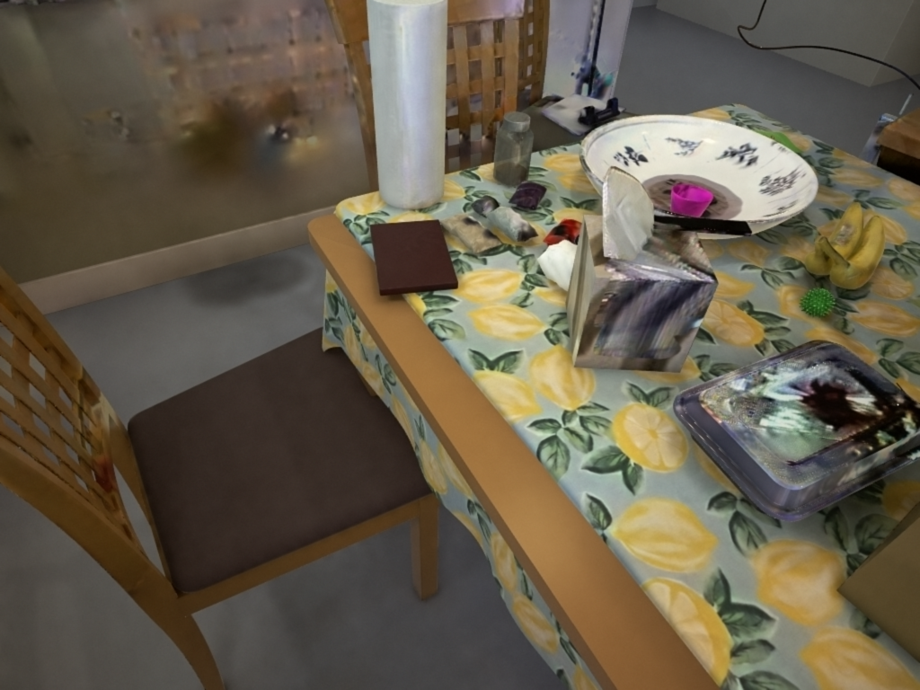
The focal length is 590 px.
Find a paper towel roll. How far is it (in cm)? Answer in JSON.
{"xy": [407, 127], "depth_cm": 79.5}
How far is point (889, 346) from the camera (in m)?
0.697
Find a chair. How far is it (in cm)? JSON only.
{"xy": [225, 488], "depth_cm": 87.9}
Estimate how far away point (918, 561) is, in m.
0.411
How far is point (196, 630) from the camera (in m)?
0.887
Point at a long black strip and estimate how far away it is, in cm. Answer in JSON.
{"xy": [730, 229], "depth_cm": 63.0}
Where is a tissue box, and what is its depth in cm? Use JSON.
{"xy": [636, 282], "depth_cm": 57.0}
